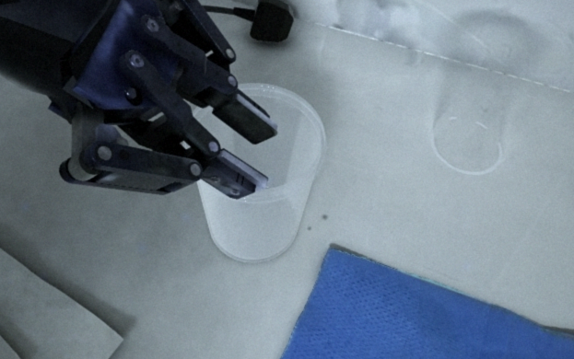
which farther pixel [381, 237] or pixel [453, 110] - Pixel [453, 110].
estimated depth of pixel [522, 154] - 526 millimetres.
nearer item, pixel [345, 171] vs pixel [214, 46] - Pixel [214, 46].
pixel [558, 322] depth - 428 millimetres.
estimated depth of pixel [433, 306] - 427 millimetres.
